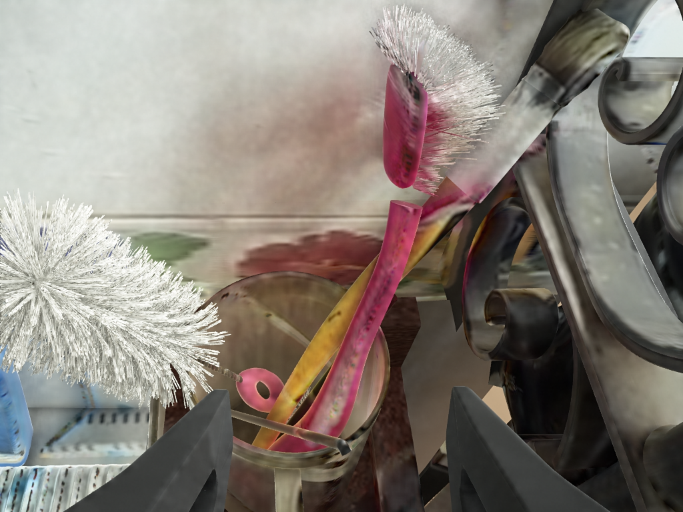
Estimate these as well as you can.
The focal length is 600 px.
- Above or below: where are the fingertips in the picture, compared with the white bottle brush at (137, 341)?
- In the picture, the fingertips are below the white bottle brush at (137, 341).
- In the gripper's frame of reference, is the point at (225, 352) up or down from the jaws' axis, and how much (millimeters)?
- Go 121 mm down.
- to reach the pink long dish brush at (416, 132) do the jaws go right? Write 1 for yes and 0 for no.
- 1
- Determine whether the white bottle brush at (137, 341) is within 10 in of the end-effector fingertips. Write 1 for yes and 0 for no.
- 1
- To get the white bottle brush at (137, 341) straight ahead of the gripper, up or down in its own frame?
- Move down.
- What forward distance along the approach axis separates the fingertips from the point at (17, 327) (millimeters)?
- Around 53 mm to go.
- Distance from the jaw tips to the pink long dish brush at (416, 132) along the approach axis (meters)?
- Approx. 0.126 m.
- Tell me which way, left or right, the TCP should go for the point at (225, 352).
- The point at (225, 352)? left.
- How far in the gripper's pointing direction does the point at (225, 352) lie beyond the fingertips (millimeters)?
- That'd be 172 mm.
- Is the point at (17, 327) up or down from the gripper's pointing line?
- It's down in the gripper's frame.
